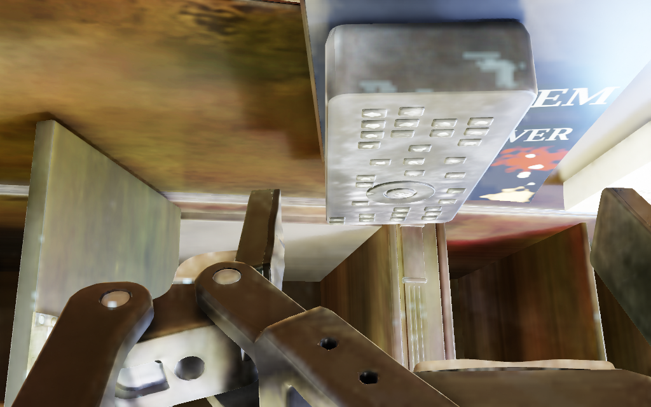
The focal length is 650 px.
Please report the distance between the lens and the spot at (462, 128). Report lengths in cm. Roughly 19.8 centimeters from the viewpoint.
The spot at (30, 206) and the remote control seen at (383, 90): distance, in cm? My estimate is 19.1 centimeters.
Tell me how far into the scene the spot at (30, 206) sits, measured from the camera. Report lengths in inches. It's roughly 11.5 inches from the lens.
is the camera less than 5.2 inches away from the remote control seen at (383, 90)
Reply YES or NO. NO
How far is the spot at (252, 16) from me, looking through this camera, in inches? Estimated at 9.3 inches.
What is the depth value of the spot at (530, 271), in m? Around 0.581 meters.
